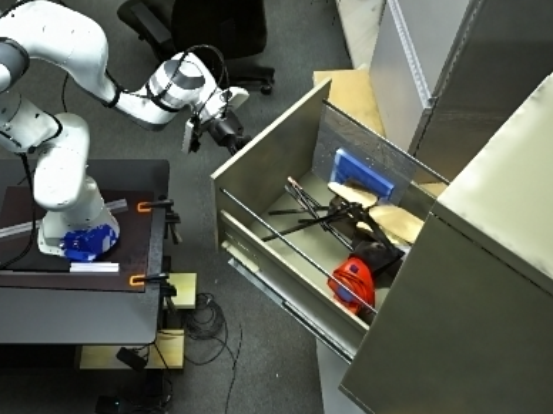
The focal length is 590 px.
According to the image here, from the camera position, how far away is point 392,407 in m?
1.17

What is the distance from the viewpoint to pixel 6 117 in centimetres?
116.6

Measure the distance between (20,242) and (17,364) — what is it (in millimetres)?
598

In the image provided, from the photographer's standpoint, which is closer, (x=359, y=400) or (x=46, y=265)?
(x=359, y=400)

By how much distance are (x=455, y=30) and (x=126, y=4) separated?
6.160ft

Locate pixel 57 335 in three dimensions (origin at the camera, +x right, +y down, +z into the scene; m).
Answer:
(-0.578, 0.339, 1.525)

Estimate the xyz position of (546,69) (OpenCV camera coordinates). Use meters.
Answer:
(0.574, -0.294, 1.318)

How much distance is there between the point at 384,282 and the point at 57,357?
1279mm

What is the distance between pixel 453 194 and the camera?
68.4cm

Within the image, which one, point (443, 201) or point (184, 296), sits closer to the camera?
point (443, 201)

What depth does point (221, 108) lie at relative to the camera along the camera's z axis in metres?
1.35

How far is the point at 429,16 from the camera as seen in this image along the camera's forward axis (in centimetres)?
131.6

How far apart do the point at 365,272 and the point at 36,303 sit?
924 mm

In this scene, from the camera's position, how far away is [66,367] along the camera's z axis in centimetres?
201.4

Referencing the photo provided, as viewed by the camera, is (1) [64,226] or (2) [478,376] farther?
(1) [64,226]

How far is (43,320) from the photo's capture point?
60.76 inches

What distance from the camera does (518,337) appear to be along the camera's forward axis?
741 millimetres
